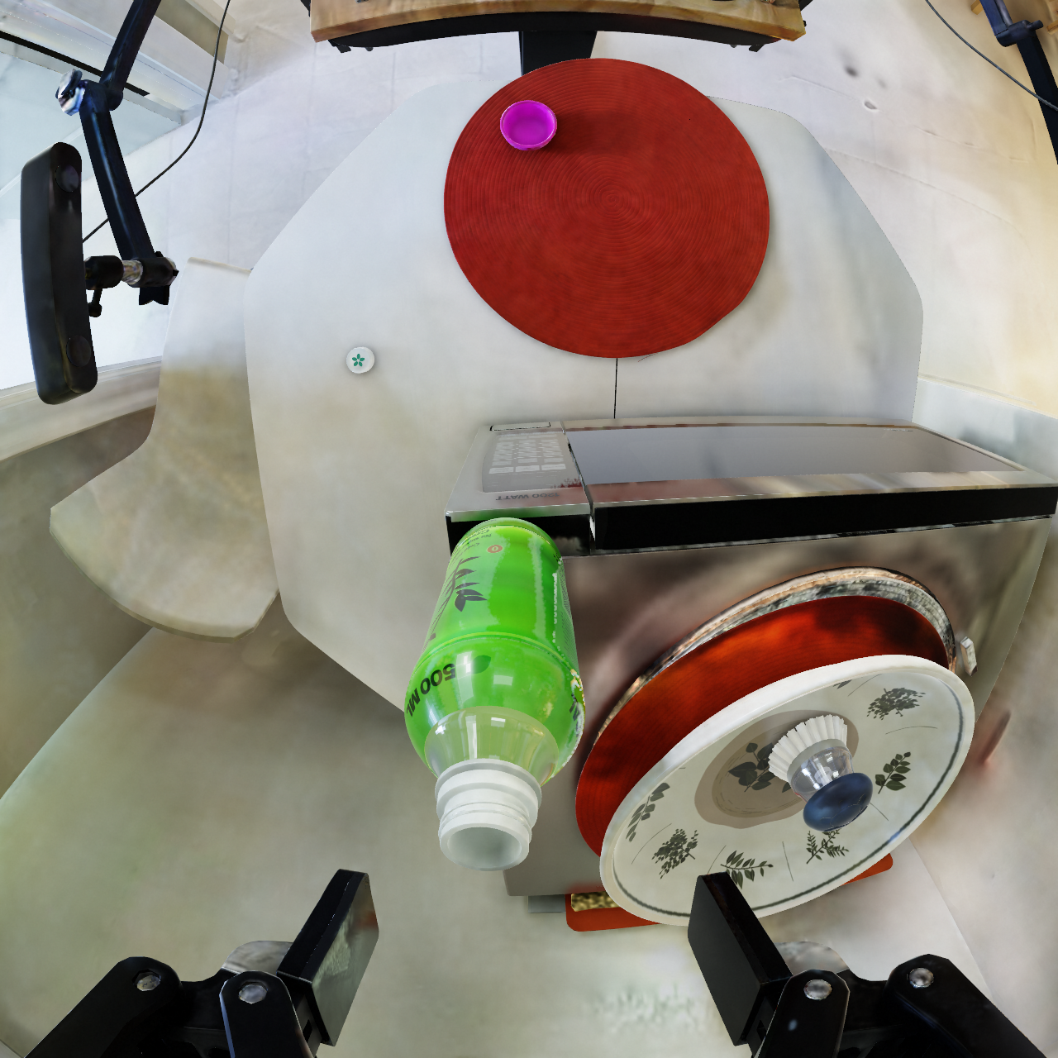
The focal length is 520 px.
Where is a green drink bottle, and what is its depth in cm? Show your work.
Pixel: (481, 646)
Opposite edges: (404, 709), (581, 681)
Apparent size = √((581 - 404)² + (709 - 681)²) = 179 px
Real size ≈ 6.3 cm
Distance = focal length · real size / apparent size = 520 · 6.3 / 179 = 18.3 cm
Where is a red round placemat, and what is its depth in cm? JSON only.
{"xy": [669, 193], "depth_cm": 47.8}
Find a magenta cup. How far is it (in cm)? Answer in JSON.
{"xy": [537, 124], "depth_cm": 44.4}
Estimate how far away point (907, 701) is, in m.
0.328
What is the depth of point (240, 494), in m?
0.873
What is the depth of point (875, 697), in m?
0.334
